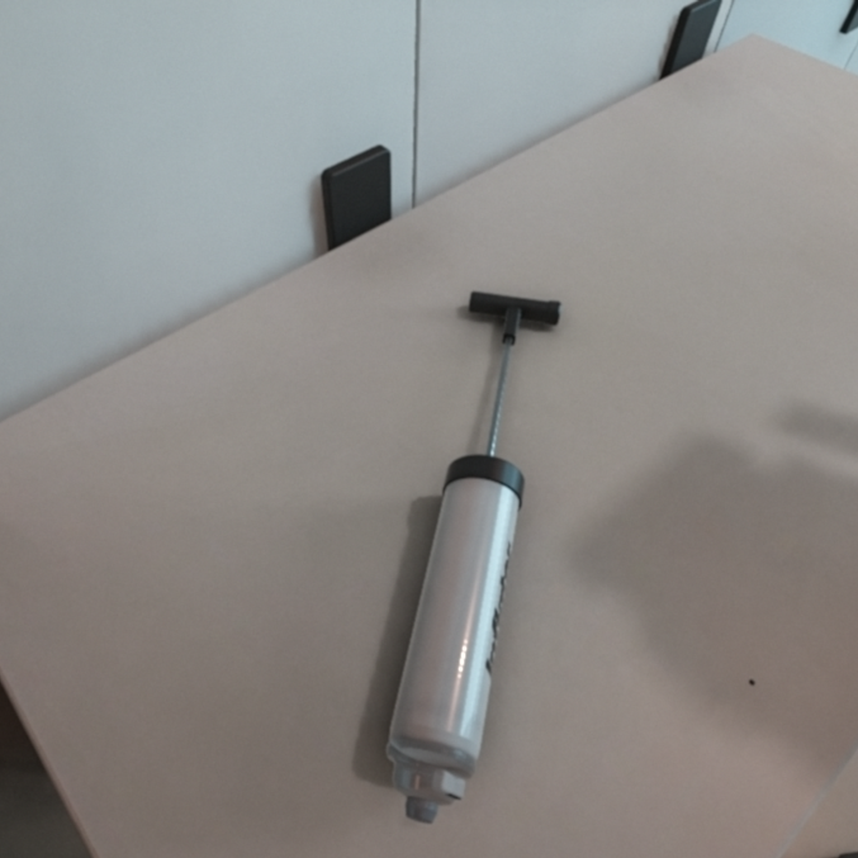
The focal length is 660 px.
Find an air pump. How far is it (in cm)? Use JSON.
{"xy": [437, 740], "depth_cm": 23.7}
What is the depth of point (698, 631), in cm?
29.7
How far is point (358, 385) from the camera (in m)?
0.38
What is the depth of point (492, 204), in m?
0.48
